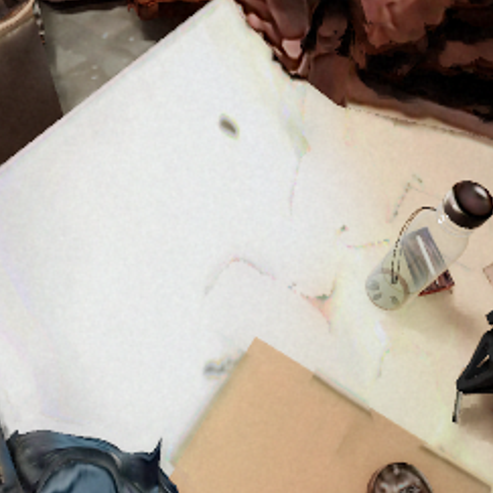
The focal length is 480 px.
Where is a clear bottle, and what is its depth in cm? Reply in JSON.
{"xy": [404, 262], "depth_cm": 62.9}
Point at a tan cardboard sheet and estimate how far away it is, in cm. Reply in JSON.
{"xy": [287, 447], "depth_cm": 62.5}
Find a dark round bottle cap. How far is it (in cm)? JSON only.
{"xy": [473, 212], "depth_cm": 52.6}
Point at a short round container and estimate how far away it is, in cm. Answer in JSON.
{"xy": [398, 483], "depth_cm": 60.5}
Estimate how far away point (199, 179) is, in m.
0.791
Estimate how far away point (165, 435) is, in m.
0.604
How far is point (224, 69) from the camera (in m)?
0.916
